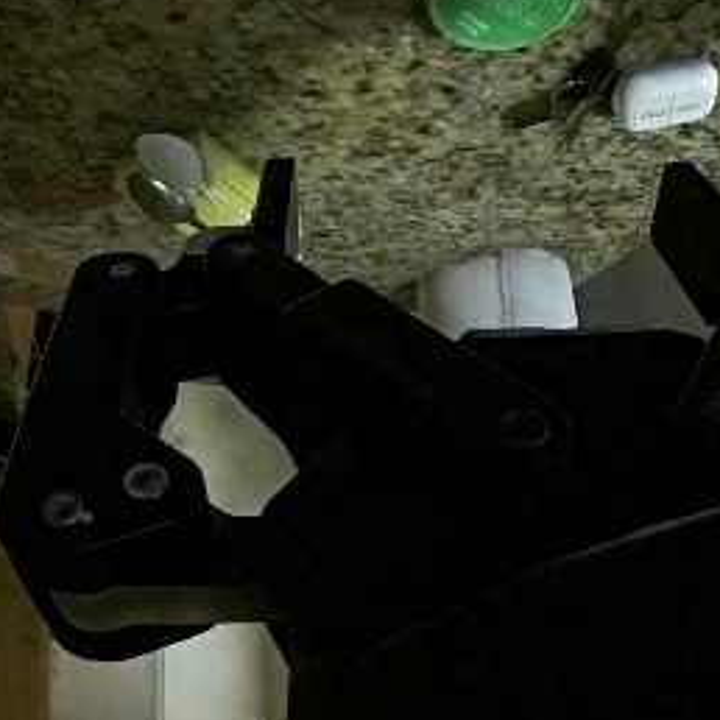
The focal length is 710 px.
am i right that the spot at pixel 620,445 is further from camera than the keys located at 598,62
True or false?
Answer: false
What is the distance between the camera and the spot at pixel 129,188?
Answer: 403 mm
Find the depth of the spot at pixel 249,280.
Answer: 105 mm
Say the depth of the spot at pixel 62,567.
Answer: 69 mm
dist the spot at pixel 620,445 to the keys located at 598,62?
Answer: 300 mm
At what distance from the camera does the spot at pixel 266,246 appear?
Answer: 113 mm
